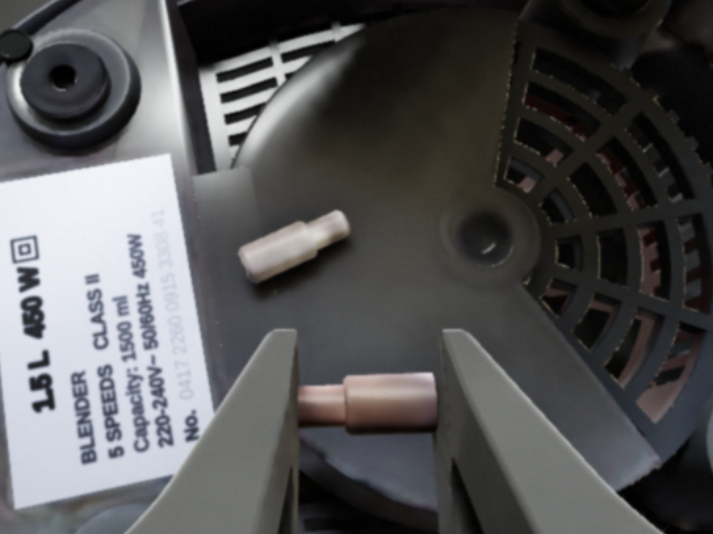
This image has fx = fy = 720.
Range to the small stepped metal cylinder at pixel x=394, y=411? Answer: The camera is 8.5 cm from the small stepped metal cylinder at pixel x=394, y=411.
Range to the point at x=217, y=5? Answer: The camera is 16.2 cm from the point at x=217, y=5.
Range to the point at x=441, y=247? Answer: The camera is 12.9 cm from the point at x=441, y=247.
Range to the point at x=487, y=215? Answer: The camera is 13.1 cm from the point at x=487, y=215.
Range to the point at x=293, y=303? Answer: The camera is 12.6 cm from the point at x=293, y=303.
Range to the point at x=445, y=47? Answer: The camera is 13.9 cm from the point at x=445, y=47.
